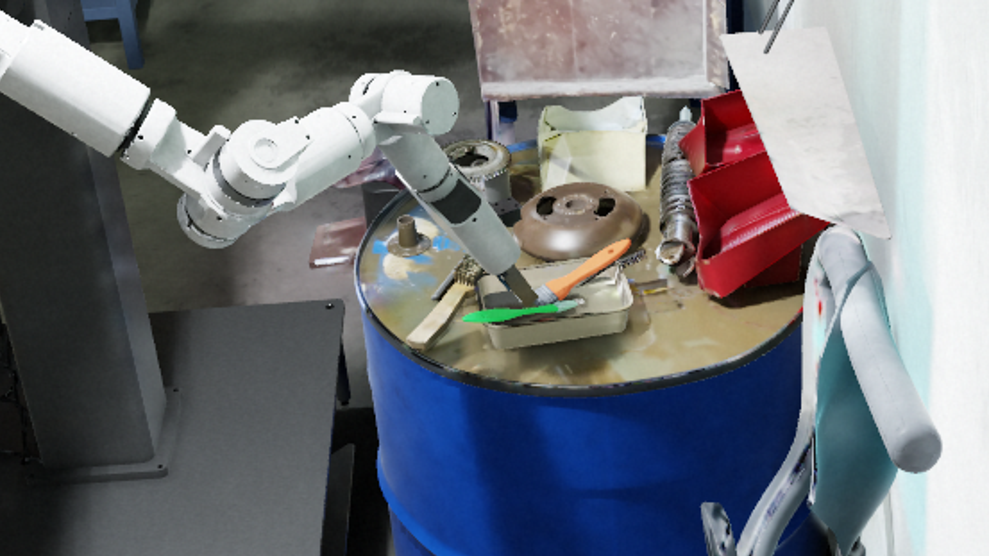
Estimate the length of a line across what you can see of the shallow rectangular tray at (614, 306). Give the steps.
True size ≈ 16.2 cm
Edge pixels: (501, 348), (631, 292)
Size in pixels = √((631 − 501)² + (348 − 292)²) = 142 px
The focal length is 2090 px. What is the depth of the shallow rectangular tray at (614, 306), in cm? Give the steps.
Depth = focal length × true size / size in pixels = 2090 × 16.2 / 142 = 238.4 cm
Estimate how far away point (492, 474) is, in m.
2.408
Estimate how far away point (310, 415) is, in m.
2.630
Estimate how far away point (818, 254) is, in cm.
205.8
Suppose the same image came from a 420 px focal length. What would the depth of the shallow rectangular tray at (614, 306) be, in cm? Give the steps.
Depth = focal length × true size / size in pixels = 420 × 16.2 / 142 = 47.9 cm
